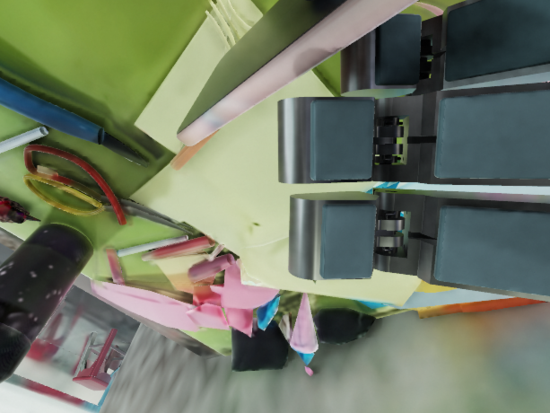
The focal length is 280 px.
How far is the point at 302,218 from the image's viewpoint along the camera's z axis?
0.084 m

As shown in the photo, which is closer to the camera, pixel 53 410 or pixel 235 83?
pixel 235 83

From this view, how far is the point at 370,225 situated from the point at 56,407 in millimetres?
1626

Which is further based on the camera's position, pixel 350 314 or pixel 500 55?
pixel 350 314

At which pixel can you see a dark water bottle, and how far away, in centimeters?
(11, 304), 29.1 centimeters

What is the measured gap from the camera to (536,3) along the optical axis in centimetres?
8.0

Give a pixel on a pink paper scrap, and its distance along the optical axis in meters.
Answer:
(128, 298), 0.475 meters

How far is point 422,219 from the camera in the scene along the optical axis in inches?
3.60

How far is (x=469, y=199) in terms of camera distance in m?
0.082

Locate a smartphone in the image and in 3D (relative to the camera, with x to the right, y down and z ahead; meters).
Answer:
(309, 32), at (0.010, -0.050, 0.080)

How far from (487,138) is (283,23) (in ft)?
0.258

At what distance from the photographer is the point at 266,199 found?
314 mm

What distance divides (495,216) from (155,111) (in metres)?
0.258

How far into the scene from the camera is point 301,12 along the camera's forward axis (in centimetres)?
9.5

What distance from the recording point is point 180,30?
8.38 inches

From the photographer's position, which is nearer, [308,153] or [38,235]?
[308,153]

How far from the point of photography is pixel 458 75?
95 millimetres

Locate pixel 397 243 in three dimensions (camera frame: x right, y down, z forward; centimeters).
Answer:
(3.9, 1.2, 9.5)

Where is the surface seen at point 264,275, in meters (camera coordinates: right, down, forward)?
(-0.016, 0.089, 0.377)

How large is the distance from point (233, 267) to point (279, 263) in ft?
0.234
